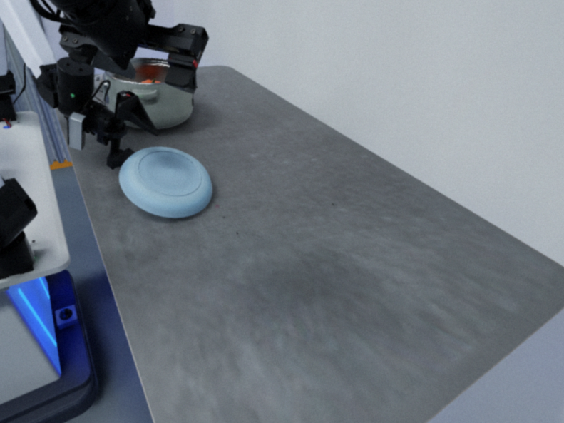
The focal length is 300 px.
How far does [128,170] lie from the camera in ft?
1.776

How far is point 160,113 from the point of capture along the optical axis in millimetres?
775

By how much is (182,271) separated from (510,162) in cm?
67.9

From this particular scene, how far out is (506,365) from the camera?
828mm

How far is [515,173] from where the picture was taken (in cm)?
72.2

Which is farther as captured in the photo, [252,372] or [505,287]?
[505,287]

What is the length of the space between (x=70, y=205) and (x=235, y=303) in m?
1.580

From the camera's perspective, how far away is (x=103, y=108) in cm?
54.1

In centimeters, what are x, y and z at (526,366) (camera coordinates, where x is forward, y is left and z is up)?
(79.6, -51.7, -34.7)

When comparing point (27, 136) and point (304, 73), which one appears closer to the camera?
point (27, 136)

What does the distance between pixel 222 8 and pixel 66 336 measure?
57.47 inches

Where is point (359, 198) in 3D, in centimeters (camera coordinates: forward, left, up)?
(74.5, -15.7, 2.7)

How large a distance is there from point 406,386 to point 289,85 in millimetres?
1000

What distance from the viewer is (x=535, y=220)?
2.354ft

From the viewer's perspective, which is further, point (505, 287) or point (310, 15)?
point (310, 15)

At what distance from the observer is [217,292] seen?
0.459 meters

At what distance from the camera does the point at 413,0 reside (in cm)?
77.8
